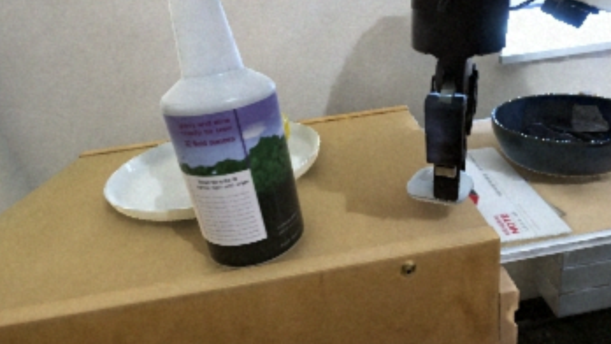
**What's the distance from my viewpoint to point (93,260)?
A) 26.1 centimeters
B) 41.7 centimeters**
B

**Who is nearer to the camera, the cabinet drawer @ (506,316) or point (157,213)?
A) point (157,213)
B) the cabinet drawer @ (506,316)**
B

**What is the distance between the cabinet drawer @ (506,316) and the spray bottle @ (227,139), measured point to point?
A) 29.9 centimeters
B) 61.7 centimeters
C) 263.2 centimeters
D) 127.4 centimeters**
A

**Calculate the distance from point (157,213) to point (65,109).
A) 34.1 centimeters
B) 48.2 centimeters
C) 17.0 centimeters
D) 24.0 centimeters**
B

**Depth estimate for point (341,323), please.
A) 15.7 centimeters
B) 35.0 centimeters
C) 23.4 centimeters**
B

**Along the viewing direction, how far away is point (569,283)?
A) 79.4 centimeters
B) 37.1 centimeters**
A

**Depth check: which is nearer the camera, point (65,109) or point (204,78)?
A) point (204,78)
B) point (65,109)**
A

